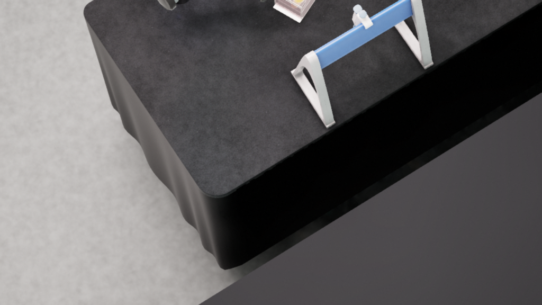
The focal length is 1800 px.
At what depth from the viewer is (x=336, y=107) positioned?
14.210ft

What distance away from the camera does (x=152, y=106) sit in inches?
171.19

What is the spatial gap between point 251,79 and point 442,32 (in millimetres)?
482

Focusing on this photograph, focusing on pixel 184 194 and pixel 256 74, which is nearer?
pixel 256 74

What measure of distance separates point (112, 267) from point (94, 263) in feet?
0.17

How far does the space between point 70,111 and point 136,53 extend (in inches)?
33.81

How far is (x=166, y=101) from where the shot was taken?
14.276 ft

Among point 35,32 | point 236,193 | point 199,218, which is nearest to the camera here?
point 236,193

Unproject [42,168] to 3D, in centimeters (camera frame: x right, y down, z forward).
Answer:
(-65.6, 4.5, 515.3)

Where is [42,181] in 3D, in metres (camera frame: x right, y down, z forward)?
(-0.656, 0.083, 5.141)

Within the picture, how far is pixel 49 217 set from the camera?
16.753 ft

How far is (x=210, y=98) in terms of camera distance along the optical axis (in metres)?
4.35

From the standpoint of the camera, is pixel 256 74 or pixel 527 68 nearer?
pixel 256 74

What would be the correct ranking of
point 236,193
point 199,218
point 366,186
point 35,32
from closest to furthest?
1. point 236,193
2. point 199,218
3. point 366,186
4. point 35,32

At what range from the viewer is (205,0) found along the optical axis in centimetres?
443.1

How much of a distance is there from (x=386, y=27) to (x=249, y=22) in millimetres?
406

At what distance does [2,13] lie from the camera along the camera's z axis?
530.7 centimetres

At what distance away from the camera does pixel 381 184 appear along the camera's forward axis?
5.10 metres

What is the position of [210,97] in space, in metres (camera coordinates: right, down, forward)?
(-0.146, -0.133, 4.350)

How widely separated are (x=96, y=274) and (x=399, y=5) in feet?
4.57

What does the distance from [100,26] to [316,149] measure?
612 mm

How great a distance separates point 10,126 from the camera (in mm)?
5196
